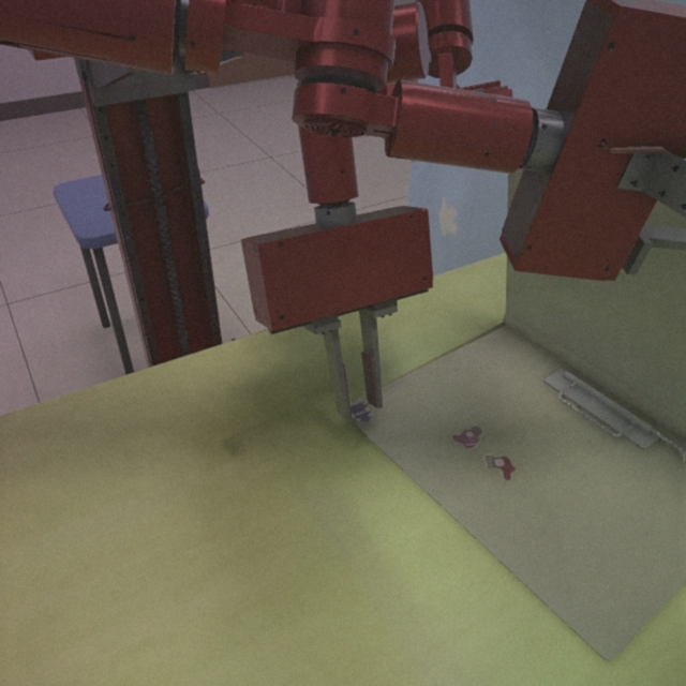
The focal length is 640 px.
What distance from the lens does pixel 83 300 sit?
6.613 feet

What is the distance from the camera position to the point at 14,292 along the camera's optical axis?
2.04m

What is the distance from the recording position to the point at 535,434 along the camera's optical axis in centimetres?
63.1

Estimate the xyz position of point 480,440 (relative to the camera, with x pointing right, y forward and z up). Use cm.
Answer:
(13.4, 62.2, -9.5)

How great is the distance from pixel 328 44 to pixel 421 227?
0.806 ft

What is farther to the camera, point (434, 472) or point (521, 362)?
point (521, 362)

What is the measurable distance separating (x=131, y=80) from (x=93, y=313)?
4.111 ft

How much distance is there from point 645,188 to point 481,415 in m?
0.31

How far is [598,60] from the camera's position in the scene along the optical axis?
0.34m

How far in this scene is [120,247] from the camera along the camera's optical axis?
3.381 feet

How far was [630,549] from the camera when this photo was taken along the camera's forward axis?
0.54m

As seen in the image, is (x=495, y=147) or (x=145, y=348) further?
(x=145, y=348)

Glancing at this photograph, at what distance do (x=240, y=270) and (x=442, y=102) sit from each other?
72.97 inches

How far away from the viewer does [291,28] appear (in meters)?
0.34

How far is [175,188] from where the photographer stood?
1.02 meters

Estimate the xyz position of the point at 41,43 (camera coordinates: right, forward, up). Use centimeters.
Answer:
(-15.4, 32.5, 15.3)

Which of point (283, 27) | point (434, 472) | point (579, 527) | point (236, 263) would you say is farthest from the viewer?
point (236, 263)
